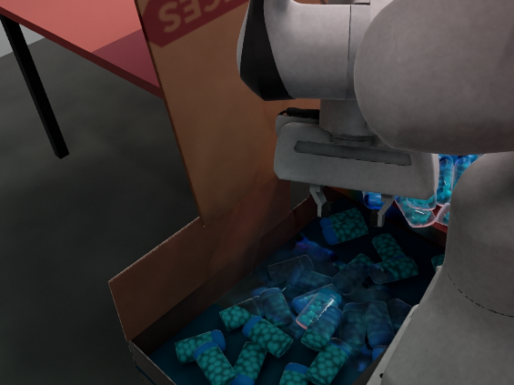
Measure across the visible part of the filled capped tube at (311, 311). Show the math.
True span ≈ 5.9 cm
Opposite edges: (297, 323), (330, 297)
Span in the image = √((330 - 297)² + (323 - 297)²) = 42 px
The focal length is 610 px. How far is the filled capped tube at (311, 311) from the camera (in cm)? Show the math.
Depth = focal length · true span / span in the image = 610 · 5.9 / 42 = 85.7 cm
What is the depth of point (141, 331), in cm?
84.7
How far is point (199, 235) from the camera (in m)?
0.837
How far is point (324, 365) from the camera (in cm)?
79.4
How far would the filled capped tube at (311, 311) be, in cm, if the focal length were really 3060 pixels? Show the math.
Depth = focal length · true span / span in the image = 3060 · 5.9 / 42 = 429.9 cm
